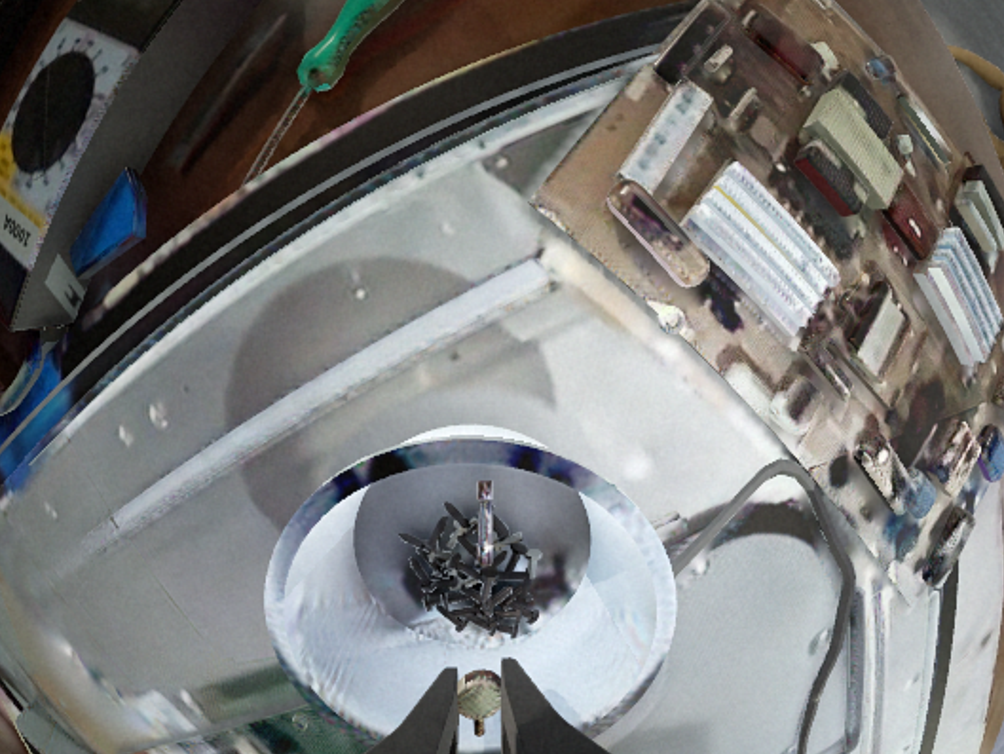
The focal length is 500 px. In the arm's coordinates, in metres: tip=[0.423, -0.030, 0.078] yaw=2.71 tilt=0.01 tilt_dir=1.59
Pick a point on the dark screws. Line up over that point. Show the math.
Dark screws: pixel (454, 561)
Spot straight below the gripper: (479, 573)
Error right in the image ≈ -0.007 m
Error up in the image ≈ 0.006 m
Image right, in the arm's axes = (cos(yaw), sin(yaw)) = (cos(2.71), sin(2.71)) = (-0.908, 0.418)
Image up, in the arm's axes = (-sin(yaw), cos(yaw)) = (-0.418, -0.908)
Move = error right × image right + error up × image up = -0.007 × (-0.908, 0.418) + 0.006 × (-0.418, -0.908) = (0.004, -0.008) m
Goal = tip + move = (0.423, -0.030) + (0.004, -0.008) = (0.427, -0.038) m
Length of the move = √(0.004² + (-0.008)²) = 0.009 m
Lined up to begin with (within 0.02 m)? 0.009 < 0.02, so yes
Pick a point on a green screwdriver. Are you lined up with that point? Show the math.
Green screwdriver: pixel (353, 27)
Spot straight below the gripper: (479, 573)
Error right in the image ≈ -0.042 m
Error up in the image ≈ 0.182 m
Image right, in the arm's axes = (cos(yaw), sin(yaw)) = (cos(2.71), sin(2.71)) = (-0.908, 0.418)
Image up, in the arm's axes = (-sin(yaw), cos(yaw)) = (-0.418, -0.908)
Move = error right × image right + error up × image up = -0.042 × (-0.908, 0.418) + 0.182 × (-0.418, -0.908) = (-0.038, -0.183) m
Goal = tip + move = (0.423, -0.030) + (-0.038, -0.183) = (0.385, -0.213) m
Length of the move = √((-0.038)² + (-0.183)²) = 0.187 m
Lined up (within 0.02 m)? 0.187 ≥ 0.02, so no
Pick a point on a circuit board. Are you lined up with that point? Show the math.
Circuit board: pixel (792, 179)
Spot straight below the gripper: (479, 573)
Error right in the image ≈ 0.102 m
Error up in the image ≈ 0.130 m
Image right, in the arm's axes = (cos(yaw), sin(yaw)) = (cos(2.71), sin(2.71)) = (-0.908, 0.418)
Image up, in the arm's axes = (-sin(yaw), cos(yaw)) = (-0.418, -0.908)
Move = error right × image right + error up × image up = 0.102 × (-0.908, 0.418) + 0.130 × (-0.418, -0.908) = (-0.147, -0.075) m
Goal = tip + move = (0.423, -0.030) + (-0.147, -0.075) = (0.276, -0.105) m
Length of the move = √((-0.147)² + (-0.075)²) = 0.165 m
Lined up (within 0.02 m)? 0.165 ≥ 0.02, so no
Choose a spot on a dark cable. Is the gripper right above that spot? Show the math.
Dark cable: pixel (830, 534)
Spot straight below the gripper: (479, 573)
Error right in the image ≈ 0.134 m
Error up in the image ≈ 0.005 m
Image right, in the arm's axes = (cos(yaw), sin(yaw)) = (cos(2.71), sin(2.71)) = (-0.908, 0.418)
Image up, in the arm's axes = (-sin(yaw), cos(yaw)) = (-0.418, -0.908)
Move = error right × image right + error up × image up = 0.134 × (-0.908, 0.418) + 0.005 × (-0.418, -0.908) = (-0.124, 0.051) m
Goal = tip + move = (0.423, -0.030) + (-0.124, 0.051) = (0.299, 0.021) m
Length of the move = √((-0.124)² + 0.051²) = 0.134 m
Lined up (within 0.02 m)? 0.134 ≥ 0.02, so no
